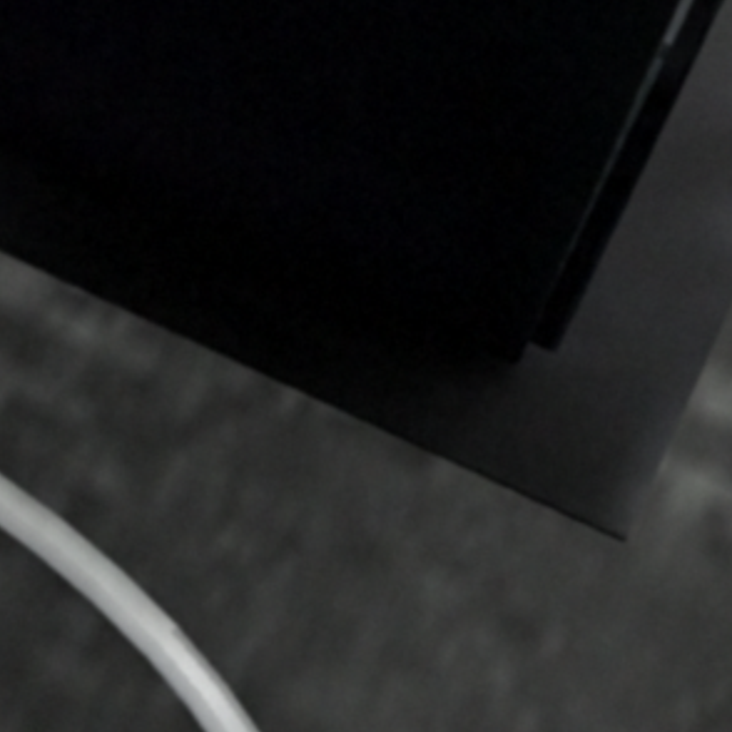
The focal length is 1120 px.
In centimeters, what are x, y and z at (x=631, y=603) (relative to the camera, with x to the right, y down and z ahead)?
(3.0, 2.7, 12.7)

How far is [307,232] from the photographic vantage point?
132 mm

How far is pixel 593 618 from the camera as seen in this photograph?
0.414 feet

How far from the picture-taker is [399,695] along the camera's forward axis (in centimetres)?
12.2

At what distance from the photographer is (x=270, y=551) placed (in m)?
0.13

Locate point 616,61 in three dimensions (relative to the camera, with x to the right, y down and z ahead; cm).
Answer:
(2.0, -2.5, 9.8)

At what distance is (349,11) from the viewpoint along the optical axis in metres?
0.10

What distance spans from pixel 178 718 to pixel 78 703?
0.038 ft

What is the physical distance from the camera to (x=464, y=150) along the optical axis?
0.367 feet

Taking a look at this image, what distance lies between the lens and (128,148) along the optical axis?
133mm

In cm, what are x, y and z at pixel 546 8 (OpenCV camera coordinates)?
(1.4, -2.9, 9.6)

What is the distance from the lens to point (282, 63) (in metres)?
0.11

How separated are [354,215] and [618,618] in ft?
0.18

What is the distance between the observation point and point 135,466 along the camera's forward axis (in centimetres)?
13.0

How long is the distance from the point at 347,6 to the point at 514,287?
3.6cm
